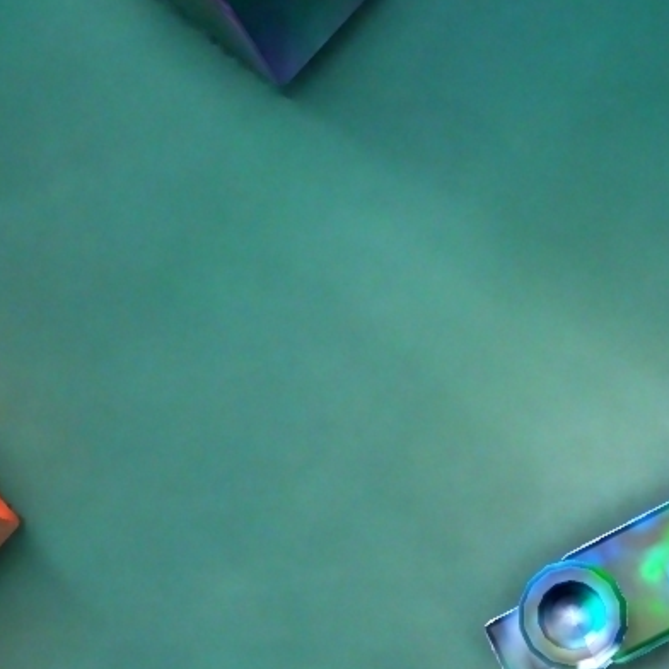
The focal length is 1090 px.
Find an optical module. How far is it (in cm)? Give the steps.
Position in the image: (625, 575)
Edges: (604, 534), (661, 644)
Size in pixels = sqrt((661 - 604)^2 + (644 - 534)^2) = 124 px
Real size ≈ 1.3 cm
Depth = focal length * real size / size in pixels = 1090 * 1.3 / 124 = 11.4 cm
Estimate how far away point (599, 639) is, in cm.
11.5
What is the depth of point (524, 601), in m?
0.12
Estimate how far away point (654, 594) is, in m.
0.12
